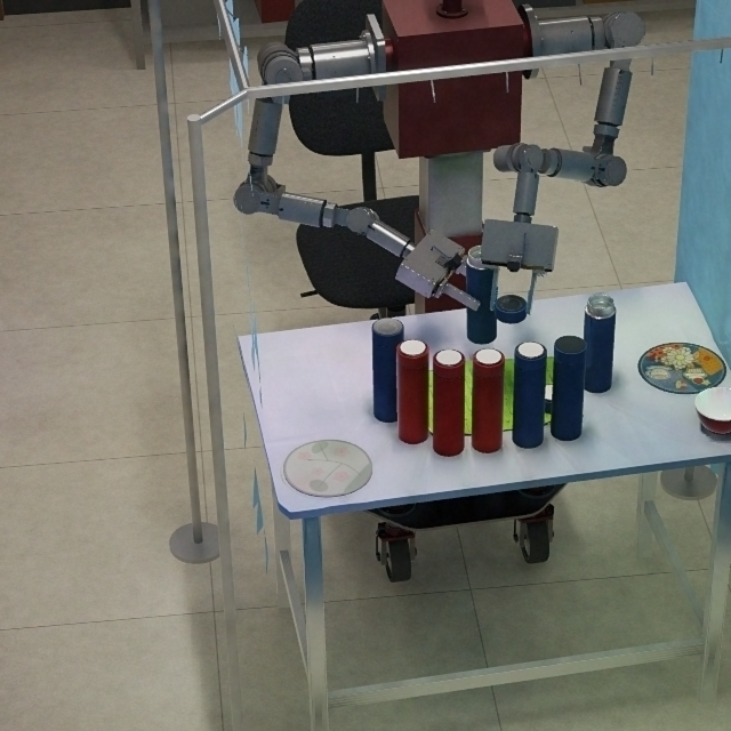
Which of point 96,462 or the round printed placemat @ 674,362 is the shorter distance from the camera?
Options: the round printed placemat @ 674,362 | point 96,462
the round printed placemat @ 674,362
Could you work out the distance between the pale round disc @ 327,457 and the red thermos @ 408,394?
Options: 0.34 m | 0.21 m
0.21 m
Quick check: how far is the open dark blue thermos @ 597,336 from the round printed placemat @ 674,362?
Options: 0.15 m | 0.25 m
0.25 m
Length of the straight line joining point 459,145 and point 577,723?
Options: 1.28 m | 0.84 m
1.28 m
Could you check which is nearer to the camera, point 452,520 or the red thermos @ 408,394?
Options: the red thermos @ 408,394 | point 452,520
the red thermos @ 408,394
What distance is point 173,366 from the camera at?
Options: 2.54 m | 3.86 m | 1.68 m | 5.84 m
5.84 m
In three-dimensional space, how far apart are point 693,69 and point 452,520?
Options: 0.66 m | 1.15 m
1.15 m
